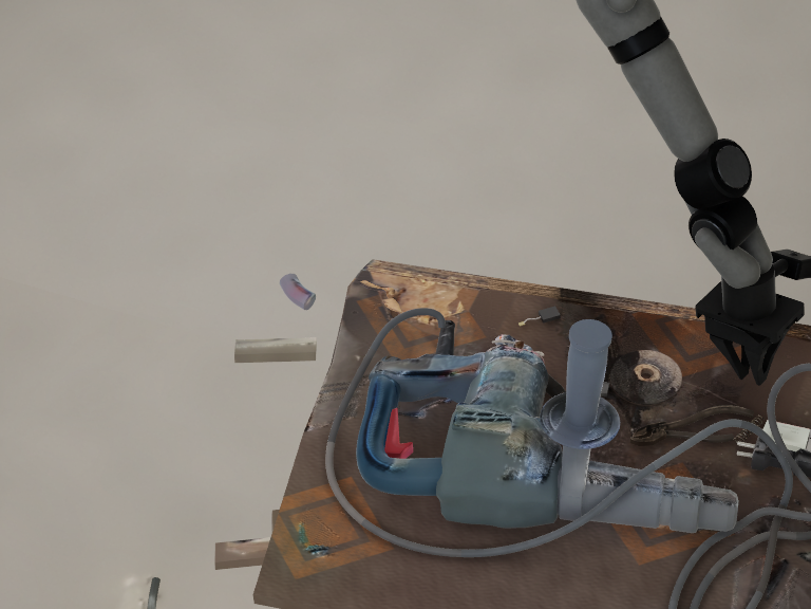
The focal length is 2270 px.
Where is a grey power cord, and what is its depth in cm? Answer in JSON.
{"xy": [778, 456], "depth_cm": 247.3}
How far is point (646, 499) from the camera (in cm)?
243.9
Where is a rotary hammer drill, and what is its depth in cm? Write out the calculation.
Location: (495, 468)
Edge pixels: (361, 425), (619, 423)
Apparent size = √((619 - 361)² + (425 - 423)²) = 258 px
True size ≈ 29.3 cm
Distance = focal length × true size / apparent size = 2270 × 29.3 / 258 = 257.8 cm
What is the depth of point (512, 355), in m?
2.548
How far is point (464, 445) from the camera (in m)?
2.461
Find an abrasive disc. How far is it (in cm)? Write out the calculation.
Location: (653, 391)
Edge pixels: (610, 377), (681, 377)
Apparent size = 681 - 610 = 71 px
True size ≈ 8.3 cm
Distance = focal length × true size / apparent size = 2270 × 8.3 / 71 = 265.4 cm
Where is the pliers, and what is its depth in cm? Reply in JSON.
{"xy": [658, 436], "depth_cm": 256.1}
